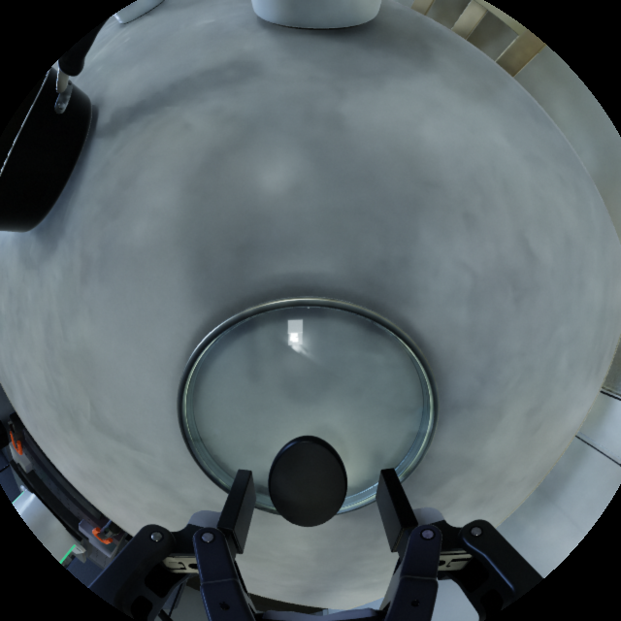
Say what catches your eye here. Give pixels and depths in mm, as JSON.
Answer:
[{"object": "black pot", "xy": [70, 171], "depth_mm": 114}, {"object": "glass lid", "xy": [292, 405], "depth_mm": 114}]

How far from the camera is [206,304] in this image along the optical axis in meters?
0.137

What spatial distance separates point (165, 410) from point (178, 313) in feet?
0.243

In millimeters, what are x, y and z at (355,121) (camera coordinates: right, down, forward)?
(29, -122, 124)

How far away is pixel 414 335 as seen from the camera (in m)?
0.139

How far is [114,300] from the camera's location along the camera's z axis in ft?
0.446

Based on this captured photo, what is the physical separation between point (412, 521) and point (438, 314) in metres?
0.115

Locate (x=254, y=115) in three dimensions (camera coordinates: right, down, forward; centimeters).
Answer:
(-3.7, -12.8, 12.3)

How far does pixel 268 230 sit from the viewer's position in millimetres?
132

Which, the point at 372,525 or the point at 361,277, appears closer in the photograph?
the point at 361,277

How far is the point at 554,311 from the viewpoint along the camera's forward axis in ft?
0.454

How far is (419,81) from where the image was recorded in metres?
0.118

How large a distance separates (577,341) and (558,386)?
0.052 metres

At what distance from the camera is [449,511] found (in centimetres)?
16.1

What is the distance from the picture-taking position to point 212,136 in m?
0.124

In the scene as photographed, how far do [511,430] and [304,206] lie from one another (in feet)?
0.825

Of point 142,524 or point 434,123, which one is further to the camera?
point 142,524
